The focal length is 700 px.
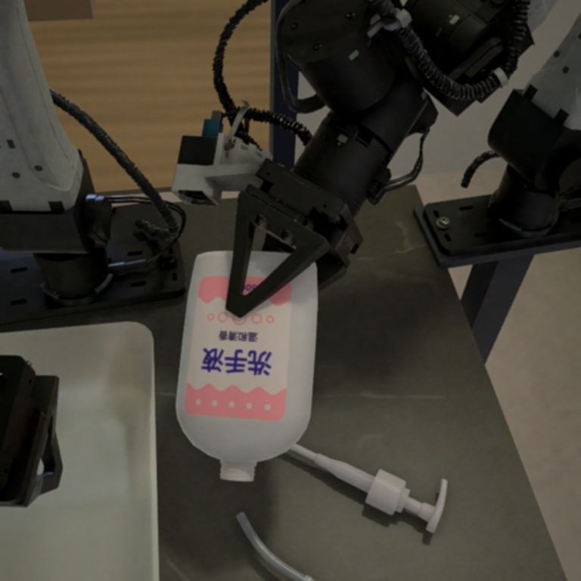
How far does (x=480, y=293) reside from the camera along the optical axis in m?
0.82

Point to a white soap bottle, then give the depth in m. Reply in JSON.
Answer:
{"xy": [259, 380], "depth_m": 0.461}

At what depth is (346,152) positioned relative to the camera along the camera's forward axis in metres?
0.48

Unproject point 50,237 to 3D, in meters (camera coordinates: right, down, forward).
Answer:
(-0.190, -0.041, 0.553)

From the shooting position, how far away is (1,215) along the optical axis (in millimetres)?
530

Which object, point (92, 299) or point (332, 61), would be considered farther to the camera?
point (92, 299)

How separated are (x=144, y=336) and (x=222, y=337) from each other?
22.0 cm

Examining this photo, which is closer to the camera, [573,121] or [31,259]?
[573,121]

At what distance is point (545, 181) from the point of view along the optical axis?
649mm

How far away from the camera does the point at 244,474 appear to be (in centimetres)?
46.9

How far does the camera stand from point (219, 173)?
506 mm

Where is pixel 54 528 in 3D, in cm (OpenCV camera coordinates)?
(-22.3, 22.5, 66.2)

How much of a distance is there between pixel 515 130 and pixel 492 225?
12.2cm

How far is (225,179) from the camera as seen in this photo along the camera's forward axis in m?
0.51

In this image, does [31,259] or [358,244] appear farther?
[31,259]

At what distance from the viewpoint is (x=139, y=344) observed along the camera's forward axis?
68.1cm

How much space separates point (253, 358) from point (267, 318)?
0.092ft

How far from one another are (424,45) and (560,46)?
0.22 metres
